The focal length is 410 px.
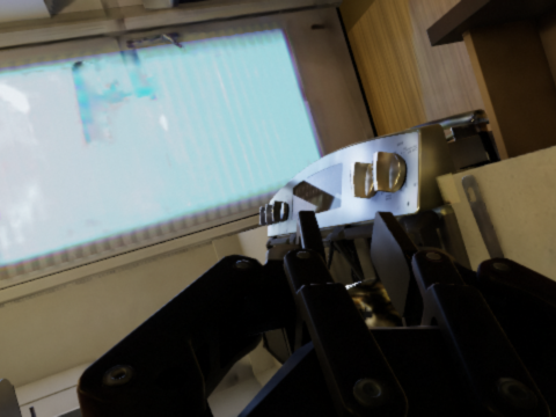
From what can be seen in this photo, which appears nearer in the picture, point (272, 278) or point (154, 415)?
point (154, 415)

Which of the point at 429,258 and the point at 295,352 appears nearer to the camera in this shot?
the point at 295,352

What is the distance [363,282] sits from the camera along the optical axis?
0.599m

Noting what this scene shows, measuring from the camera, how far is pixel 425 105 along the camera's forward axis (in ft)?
5.888

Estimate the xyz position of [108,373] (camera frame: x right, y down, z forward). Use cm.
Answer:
(-3.2, 3.2, 7.9)

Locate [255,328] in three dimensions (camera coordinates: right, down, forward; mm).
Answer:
(-7, 36, 122)

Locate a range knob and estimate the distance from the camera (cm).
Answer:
(382, 169), 54.2 cm

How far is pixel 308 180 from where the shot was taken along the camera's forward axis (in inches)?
36.16

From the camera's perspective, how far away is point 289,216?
1.027 metres

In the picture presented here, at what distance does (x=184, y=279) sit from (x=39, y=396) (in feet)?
2.178

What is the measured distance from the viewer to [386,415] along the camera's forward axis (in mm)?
67

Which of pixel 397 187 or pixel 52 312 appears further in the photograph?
pixel 52 312

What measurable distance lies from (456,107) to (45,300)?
6.012 ft

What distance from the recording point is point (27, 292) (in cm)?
164.2

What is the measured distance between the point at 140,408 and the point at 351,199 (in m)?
0.632

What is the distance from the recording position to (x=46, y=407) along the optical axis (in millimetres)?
1235

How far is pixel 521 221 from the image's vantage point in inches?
15.88

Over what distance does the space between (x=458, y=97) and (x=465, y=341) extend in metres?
1.733
